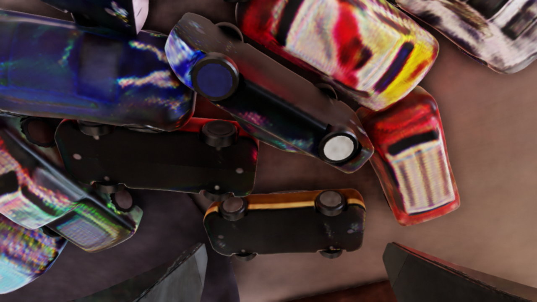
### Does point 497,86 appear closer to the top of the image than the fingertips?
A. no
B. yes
B

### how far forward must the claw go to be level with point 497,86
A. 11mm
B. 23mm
B

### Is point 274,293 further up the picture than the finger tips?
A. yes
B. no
B

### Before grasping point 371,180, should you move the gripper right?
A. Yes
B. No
A

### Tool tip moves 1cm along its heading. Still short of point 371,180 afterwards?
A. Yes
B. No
A

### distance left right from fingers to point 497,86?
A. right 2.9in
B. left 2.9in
A

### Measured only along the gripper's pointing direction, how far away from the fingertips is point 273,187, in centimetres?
2.1cm

